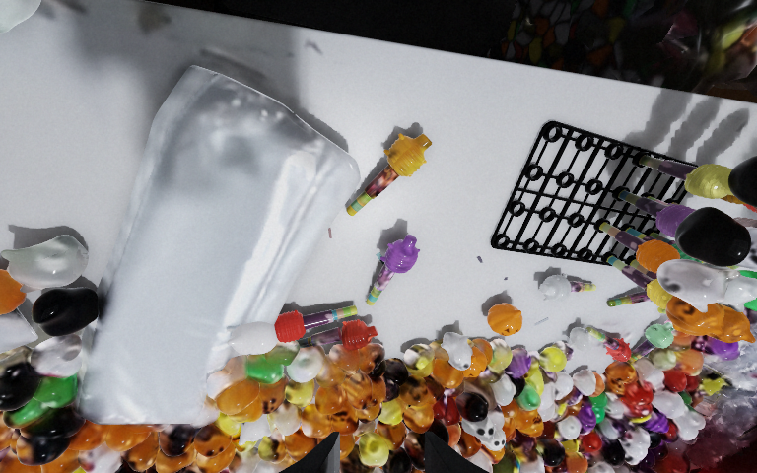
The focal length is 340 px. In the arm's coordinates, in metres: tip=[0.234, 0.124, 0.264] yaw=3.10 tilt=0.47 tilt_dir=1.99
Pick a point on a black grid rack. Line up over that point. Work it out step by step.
Black grid rack: at (546, 130)
Where the gripper would land: (332, 228)
Gap right in the picture: about 0.186 m
Gap up in the picture: about 0.075 m
Picture right, in the arm's axes = (cos(yaw), sin(yaw)) = (cos(3.10), sin(3.10)) = (-0.999, 0.042)
Picture up, in the arm's axes = (-sin(yaw), cos(yaw)) = (-0.042, -0.999)
Move = gap right * picture right + gap up * picture up = 0.186 * (-0.999, 0.042) + 0.075 * (-0.042, -0.999) = (-0.189, -0.067) m
Goal = tip + move = (0.234, 0.124) + (-0.189, -0.067) = (0.045, 0.057) m
Distance to move = sqrt((-0.189)^2 + (-0.067)^2) = 0.201 m
Lined up before moving (within 0.02 m)? 0.201 >= 0.02, so no
